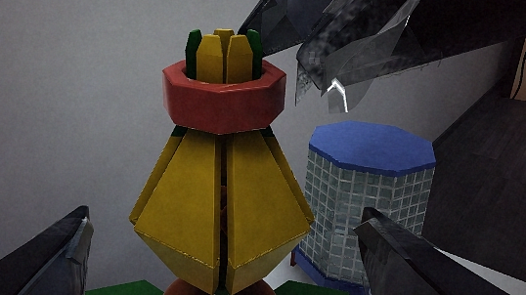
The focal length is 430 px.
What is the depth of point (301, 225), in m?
0.10
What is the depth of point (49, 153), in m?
0.54
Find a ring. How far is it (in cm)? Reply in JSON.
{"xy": [217, 110], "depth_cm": 8.9}
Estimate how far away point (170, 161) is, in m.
0.10
